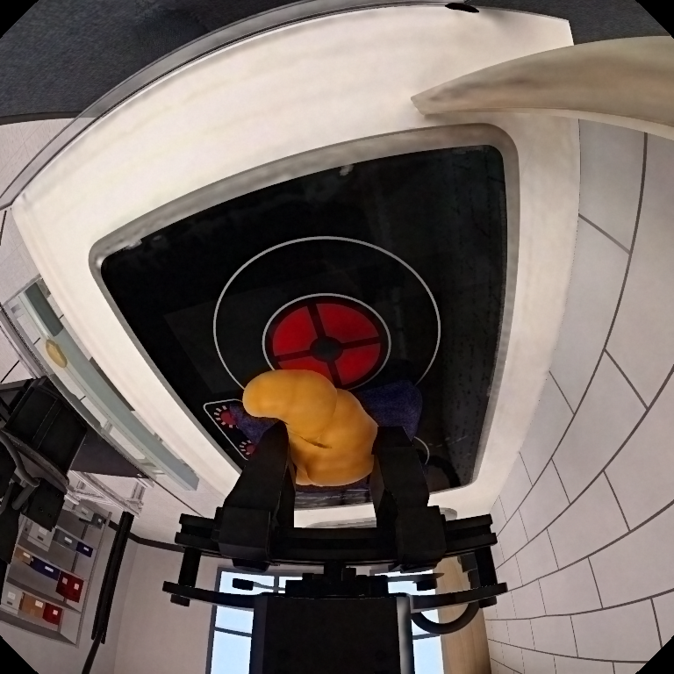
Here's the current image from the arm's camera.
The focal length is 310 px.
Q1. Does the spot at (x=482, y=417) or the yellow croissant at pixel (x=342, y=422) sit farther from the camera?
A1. The spot at (x=482, y=417).

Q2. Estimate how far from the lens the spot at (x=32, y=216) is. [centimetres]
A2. 9.5 centimetres.

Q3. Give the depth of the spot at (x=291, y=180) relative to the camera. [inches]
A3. 3.8 inches.

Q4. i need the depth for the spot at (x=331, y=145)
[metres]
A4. 0.092 metres.

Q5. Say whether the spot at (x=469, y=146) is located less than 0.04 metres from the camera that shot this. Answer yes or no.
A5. No.

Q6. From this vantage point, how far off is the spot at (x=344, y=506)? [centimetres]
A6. 25.9 centimetres.

